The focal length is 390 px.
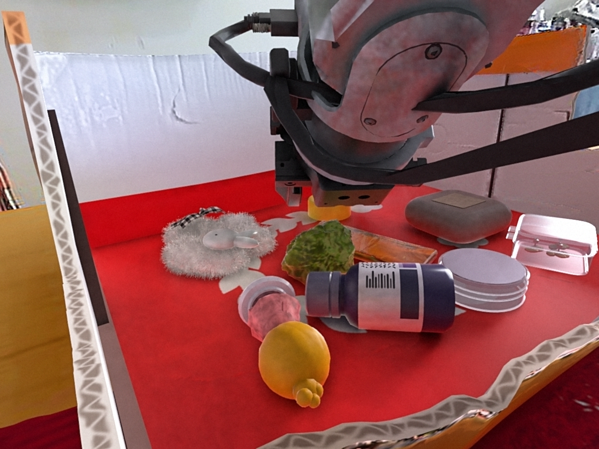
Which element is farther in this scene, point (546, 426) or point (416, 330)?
point (416, 330)

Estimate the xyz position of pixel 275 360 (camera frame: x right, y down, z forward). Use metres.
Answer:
(-0.007, 0.041, 0.118)

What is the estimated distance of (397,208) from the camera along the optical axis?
29.3cm

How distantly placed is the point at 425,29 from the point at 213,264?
0.477 feet

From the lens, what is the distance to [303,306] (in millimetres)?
177

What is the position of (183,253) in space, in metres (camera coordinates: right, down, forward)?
(-0.060, 0.015, 0.203)

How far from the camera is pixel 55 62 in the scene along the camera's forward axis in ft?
0.667

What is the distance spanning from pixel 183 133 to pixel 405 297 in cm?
17.5

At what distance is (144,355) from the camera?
0.491 feet

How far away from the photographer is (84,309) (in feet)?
0.327

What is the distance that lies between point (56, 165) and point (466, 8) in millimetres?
119

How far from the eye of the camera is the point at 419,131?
13.9 cm

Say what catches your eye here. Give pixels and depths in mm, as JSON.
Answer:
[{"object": "white fluffy scrunchie", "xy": [207, 248], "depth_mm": 202}, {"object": "pale round container", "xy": [484, 287], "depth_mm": 163}, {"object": "grey compact case", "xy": [471, 209], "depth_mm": 229}, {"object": "purple bottle", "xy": [420, 287], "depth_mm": 145}]

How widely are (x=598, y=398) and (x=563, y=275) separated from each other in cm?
7.4

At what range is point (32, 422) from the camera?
5.14 inches

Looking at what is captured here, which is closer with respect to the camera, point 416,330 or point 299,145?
point 299,145

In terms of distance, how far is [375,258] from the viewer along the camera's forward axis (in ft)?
0.685
